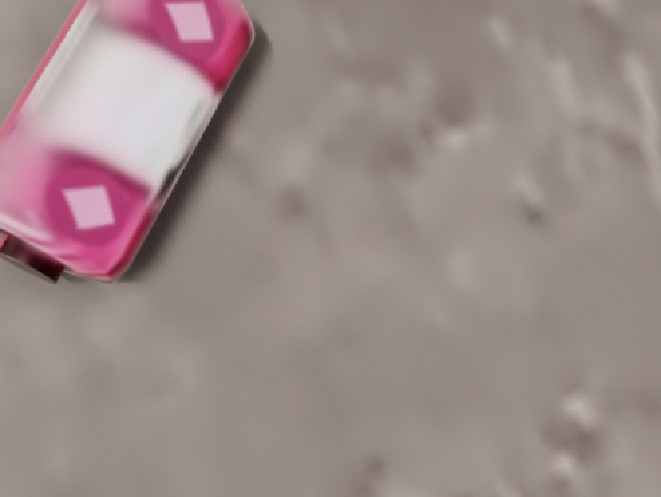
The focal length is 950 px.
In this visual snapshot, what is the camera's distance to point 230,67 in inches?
12.82

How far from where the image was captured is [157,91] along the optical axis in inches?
11.86

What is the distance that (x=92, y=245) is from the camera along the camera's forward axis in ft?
0.960

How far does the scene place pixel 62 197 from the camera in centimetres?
28.6

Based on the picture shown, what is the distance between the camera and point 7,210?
0.936ft

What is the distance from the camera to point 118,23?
301 mm

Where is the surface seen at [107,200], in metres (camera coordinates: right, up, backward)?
(-0.069, 0.015, -0.293)

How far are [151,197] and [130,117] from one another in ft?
0.089

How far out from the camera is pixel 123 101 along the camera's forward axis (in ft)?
0.971

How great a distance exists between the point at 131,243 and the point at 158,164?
2.7 centimetres

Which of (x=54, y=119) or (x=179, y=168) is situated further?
(x=179, y=168)

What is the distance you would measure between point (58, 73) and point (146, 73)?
0.091 ft

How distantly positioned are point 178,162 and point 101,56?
42 mm

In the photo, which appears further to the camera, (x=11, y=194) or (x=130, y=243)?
(x=130, y=243)

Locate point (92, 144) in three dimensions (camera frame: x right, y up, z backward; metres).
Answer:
(-0.073, 0.032, -0.291)

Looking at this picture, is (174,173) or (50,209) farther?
(174,173)

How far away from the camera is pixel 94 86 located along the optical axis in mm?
295
